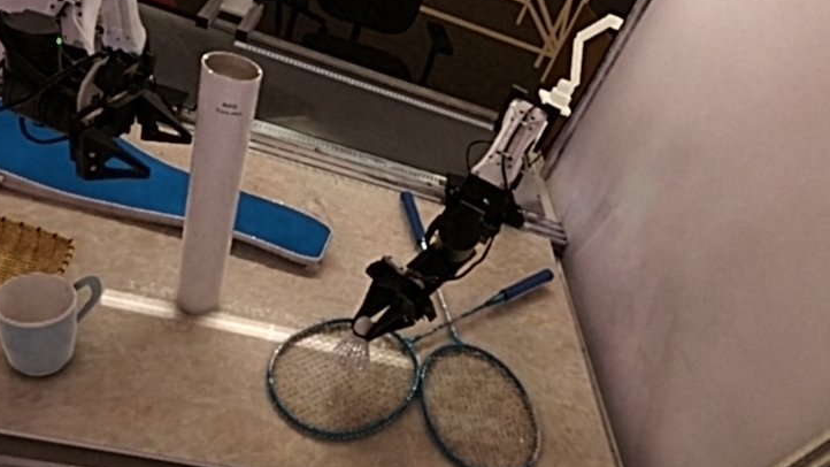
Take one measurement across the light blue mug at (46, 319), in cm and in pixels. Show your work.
Real span ≈ 12.4 cm
Opposite edges: (46, 274), (46, 373)
Span in the image = 373 - 274 = 99 px
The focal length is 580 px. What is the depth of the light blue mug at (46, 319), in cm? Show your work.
Depth = focal length * real span / span in the image = 580 * 12.4 / 99 = 72.6 cm
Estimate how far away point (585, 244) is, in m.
1.331
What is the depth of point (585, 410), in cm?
101.2
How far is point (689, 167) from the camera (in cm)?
104.3
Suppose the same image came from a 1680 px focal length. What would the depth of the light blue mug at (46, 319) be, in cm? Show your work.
Depth = focal length * real span / span in the image = 1680 * 12.4 / 99 = 210.4 cm
